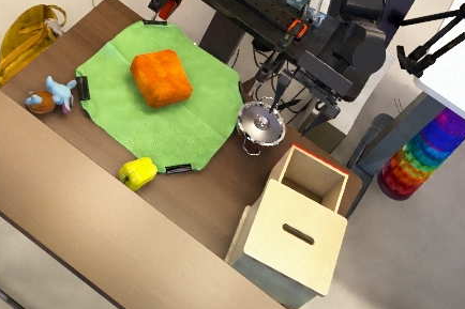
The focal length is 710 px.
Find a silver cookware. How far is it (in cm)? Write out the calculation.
Position in the image: (254, 114)
Edge pixels: (243, 105), (280, 142)
Apparent size = √((280 - 243)² + (142 - 105)²) = 52 px
True size ≈ 9.8 cm
Distance from the camera = focal length × true size / apparent size = 710 × 9.8 / 52 = 133.8 cm
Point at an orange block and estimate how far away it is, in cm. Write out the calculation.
Position in the image: (156, 86)
Edge pixels: (150, 53), (172, 103)
Apparent size = √((172 - 150)² + (103 - 53)²) = 55 px
True size ≈ 10.3 cm
Distance from the camera = focal length × true size / apparent size = 710 × 10.3 / 55 = 133.0 cm
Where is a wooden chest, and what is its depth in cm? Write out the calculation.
Position in the image: (303, 204)
Edge pixels: (252, 205), (338, 253)
Apparent size = √((338 - 252)² + (253 - 205)²) = 98 px
True size ≈ 16.7 cm
Distance from the camera = focal length × true size / apparent size = 710 × 16.7 / 98 = 121.0 cm
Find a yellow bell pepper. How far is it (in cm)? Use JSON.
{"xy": [133, 169], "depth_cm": 117.9}
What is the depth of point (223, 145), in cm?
132.0
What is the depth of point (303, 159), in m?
1.260
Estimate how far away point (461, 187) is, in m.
2.393
